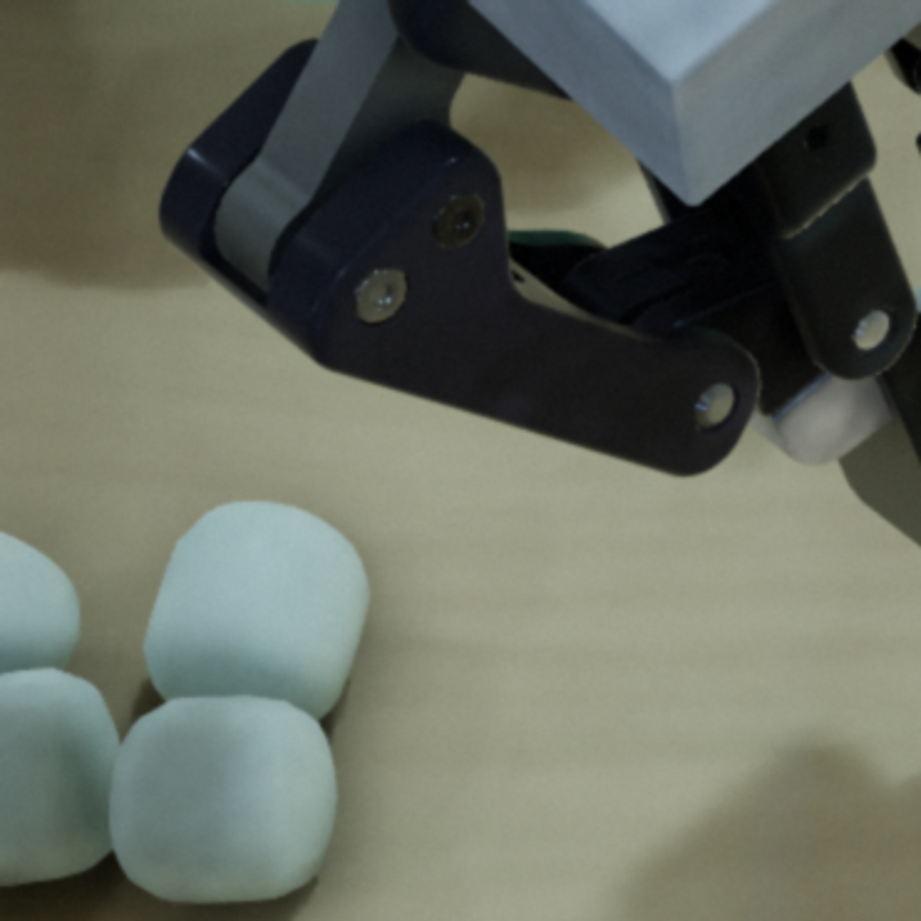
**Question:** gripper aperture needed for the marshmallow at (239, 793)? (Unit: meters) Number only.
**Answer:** 0.026

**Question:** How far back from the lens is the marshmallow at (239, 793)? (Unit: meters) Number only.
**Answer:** 0.682

